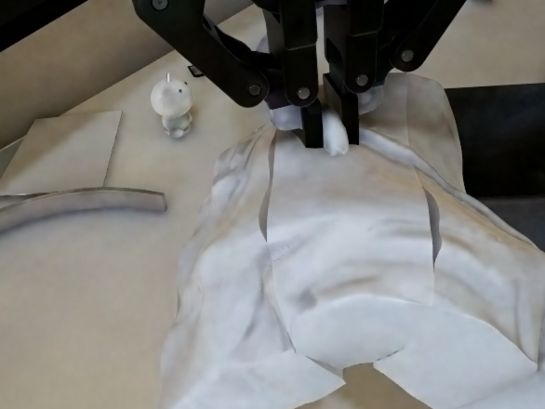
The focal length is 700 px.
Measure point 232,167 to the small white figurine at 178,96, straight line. About 450 mm.
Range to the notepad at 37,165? About 757 mm.
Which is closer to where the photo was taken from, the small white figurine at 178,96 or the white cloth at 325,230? The white cloth.
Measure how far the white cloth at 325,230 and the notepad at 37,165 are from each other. About 588 mm.
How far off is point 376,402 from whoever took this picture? About 511 mm.
